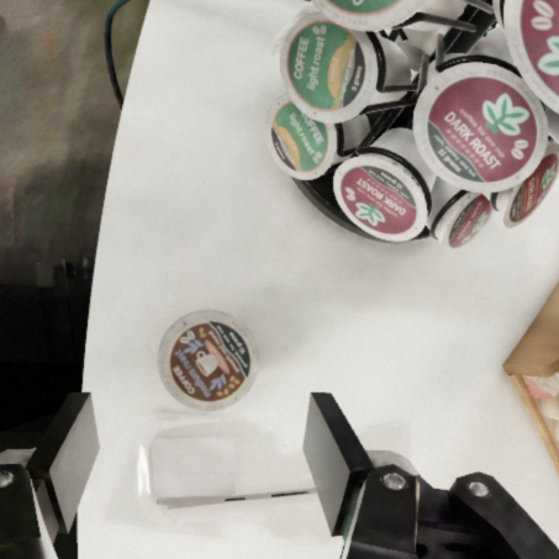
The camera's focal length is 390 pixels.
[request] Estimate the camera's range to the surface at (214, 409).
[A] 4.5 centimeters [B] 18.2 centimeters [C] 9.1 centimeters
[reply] [B]
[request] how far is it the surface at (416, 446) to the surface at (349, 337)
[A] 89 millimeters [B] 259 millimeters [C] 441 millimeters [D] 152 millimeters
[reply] [A]
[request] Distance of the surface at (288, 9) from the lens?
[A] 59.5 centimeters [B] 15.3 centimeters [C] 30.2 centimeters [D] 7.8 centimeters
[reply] [C]
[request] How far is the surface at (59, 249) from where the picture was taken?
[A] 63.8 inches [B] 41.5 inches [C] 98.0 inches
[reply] [B]
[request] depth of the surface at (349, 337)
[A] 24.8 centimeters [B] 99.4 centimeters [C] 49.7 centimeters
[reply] [A]
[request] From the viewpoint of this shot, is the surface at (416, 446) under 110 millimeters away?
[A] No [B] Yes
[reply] [A]
